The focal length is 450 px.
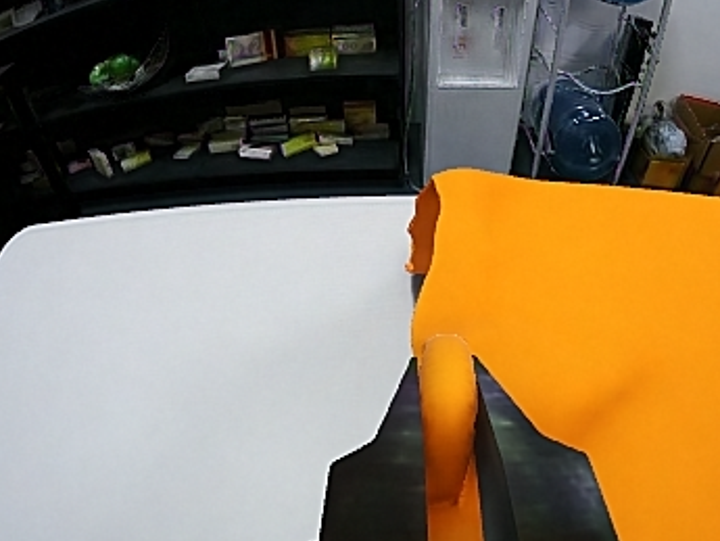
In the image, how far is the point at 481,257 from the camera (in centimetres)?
12.3

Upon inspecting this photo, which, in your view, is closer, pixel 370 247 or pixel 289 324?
pixel 289 324

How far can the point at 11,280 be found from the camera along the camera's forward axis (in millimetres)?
339

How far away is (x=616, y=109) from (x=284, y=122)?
4.408ft

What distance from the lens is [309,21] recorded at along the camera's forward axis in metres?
1.536

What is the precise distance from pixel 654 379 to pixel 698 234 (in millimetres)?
62

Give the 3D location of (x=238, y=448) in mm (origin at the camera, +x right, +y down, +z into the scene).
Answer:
(-68, 96, 231)

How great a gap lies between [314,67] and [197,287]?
1.214 metres

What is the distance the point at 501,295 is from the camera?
0.116 meters

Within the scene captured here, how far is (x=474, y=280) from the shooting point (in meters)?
0.118

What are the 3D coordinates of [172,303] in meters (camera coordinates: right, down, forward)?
(-0.134, 0.022, 0.304)

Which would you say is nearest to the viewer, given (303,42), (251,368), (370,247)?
(251,368)

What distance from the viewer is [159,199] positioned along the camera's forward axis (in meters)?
1.667

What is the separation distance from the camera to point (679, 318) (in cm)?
10.9

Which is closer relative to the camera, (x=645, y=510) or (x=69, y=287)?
(x=645, y=510)

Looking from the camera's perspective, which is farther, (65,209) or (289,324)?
(65,209)

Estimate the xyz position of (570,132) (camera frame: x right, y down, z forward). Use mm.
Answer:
(686, -468, 1345)

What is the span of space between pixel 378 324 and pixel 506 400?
213 mm

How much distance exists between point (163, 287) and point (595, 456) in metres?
0.302

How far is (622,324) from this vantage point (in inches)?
4.29

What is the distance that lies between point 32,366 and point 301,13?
1606mm

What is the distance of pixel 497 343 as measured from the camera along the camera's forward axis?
0.327ft

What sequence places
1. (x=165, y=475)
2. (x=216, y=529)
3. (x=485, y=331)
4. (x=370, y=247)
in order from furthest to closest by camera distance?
(x=370, y=247) > (x=165, y=475) > (x=216, y=529) > (x=485, y=331)
